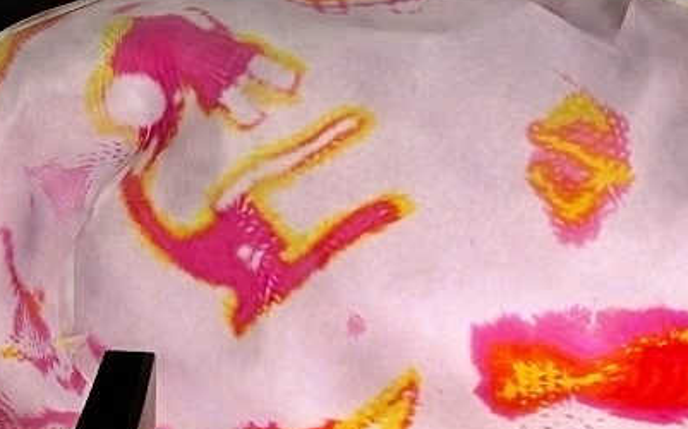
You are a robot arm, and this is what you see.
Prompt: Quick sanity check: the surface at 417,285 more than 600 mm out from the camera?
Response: nope

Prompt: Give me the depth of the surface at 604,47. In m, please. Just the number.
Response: 0.297

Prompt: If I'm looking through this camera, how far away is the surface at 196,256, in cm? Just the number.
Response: 28.9

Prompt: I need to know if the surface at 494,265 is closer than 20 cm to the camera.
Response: nope

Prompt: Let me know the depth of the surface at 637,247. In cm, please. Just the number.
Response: 27.9

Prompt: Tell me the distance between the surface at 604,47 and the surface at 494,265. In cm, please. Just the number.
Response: 6.5

